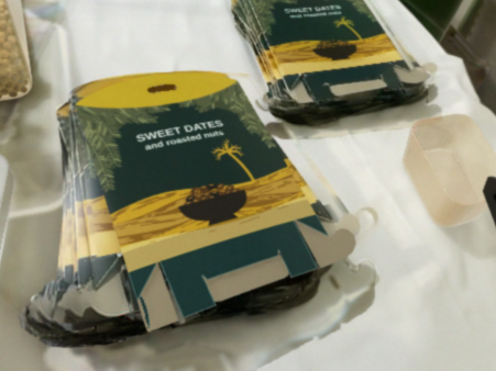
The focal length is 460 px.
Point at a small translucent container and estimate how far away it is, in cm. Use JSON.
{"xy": [442, 169], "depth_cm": 49.0}
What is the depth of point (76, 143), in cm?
38.3
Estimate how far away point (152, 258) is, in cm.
31.9
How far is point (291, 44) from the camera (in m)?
0.531
